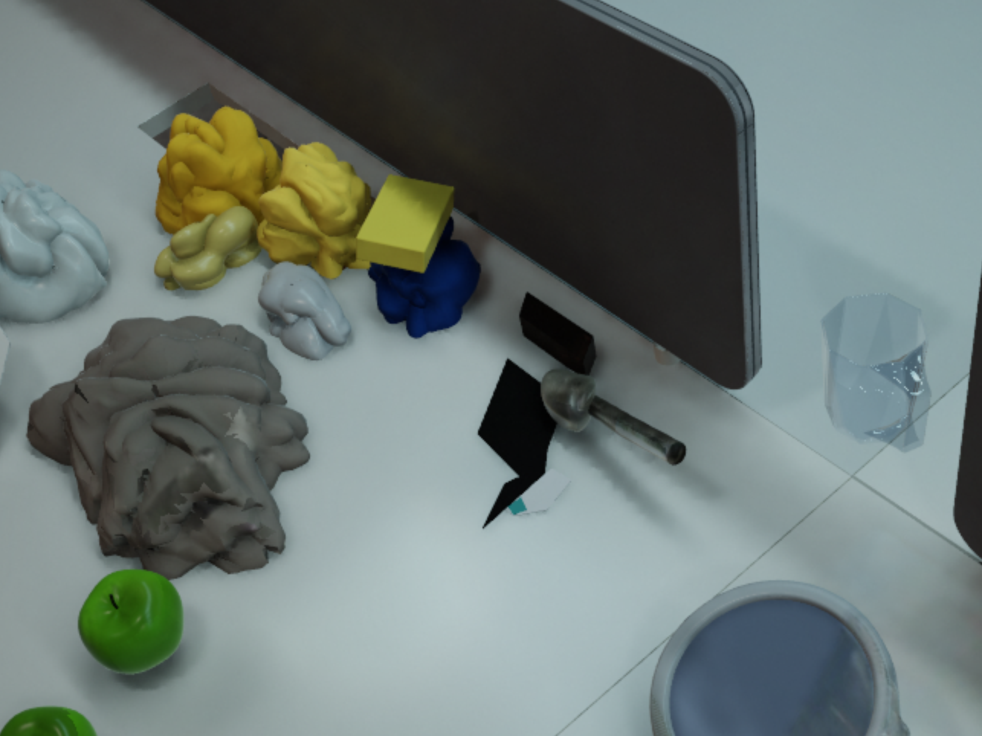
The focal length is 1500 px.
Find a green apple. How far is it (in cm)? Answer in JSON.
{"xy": [133, 602], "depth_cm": 115.0}
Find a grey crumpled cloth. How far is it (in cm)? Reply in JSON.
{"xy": [214, 478], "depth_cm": 122.7}
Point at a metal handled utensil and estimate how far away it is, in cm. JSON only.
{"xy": [562, 402], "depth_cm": 124.6}
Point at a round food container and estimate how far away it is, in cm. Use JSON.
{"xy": [727, 695], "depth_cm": 99.7}
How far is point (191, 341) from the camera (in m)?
1.330
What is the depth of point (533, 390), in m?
1.308
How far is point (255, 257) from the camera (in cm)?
149.2
